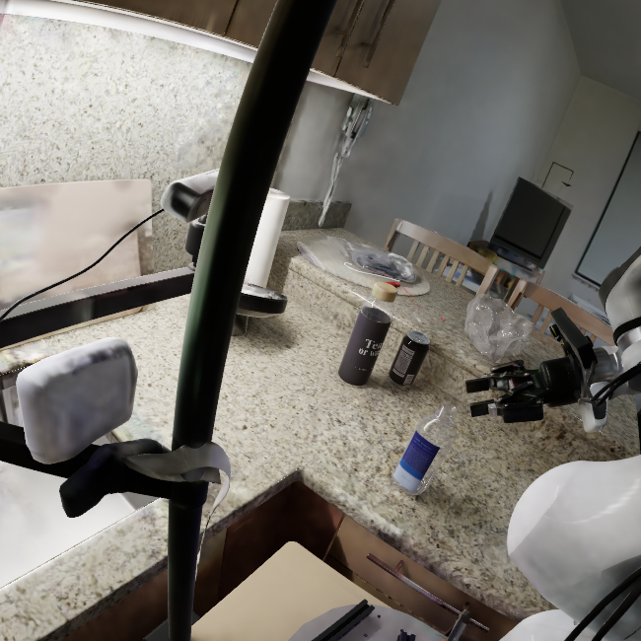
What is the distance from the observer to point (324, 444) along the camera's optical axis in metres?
0.771

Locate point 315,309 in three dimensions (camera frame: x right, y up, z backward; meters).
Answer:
(-0.015, 0.031, -1.227)

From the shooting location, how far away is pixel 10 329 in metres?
0.302

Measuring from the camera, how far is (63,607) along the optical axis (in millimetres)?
379

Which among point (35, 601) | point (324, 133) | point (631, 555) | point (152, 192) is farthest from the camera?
point (324, 133)

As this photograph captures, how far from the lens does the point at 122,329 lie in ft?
2.961

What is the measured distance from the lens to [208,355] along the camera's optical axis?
248 mm

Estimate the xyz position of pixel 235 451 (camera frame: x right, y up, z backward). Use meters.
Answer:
(-0.143, -0.210, -0.697)

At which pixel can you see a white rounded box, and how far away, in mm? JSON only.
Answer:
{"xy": [59, 404], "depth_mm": 246}

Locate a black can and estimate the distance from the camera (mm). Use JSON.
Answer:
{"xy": [408, 363], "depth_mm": 979}

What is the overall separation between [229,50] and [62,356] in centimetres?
91.1

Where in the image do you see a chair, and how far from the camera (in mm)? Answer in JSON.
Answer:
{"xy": [422, 233], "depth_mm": 1712}

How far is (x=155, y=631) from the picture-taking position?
0.433 metres

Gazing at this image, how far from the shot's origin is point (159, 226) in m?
1.034

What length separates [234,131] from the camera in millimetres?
200

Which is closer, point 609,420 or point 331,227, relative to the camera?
point 609,420

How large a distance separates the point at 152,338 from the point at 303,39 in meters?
0.825

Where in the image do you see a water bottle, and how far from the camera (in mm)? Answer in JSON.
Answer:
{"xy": [436, 430], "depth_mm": 652}

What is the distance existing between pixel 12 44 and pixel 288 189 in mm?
944

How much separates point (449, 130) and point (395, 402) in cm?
161.6

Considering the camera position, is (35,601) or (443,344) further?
(443,344)
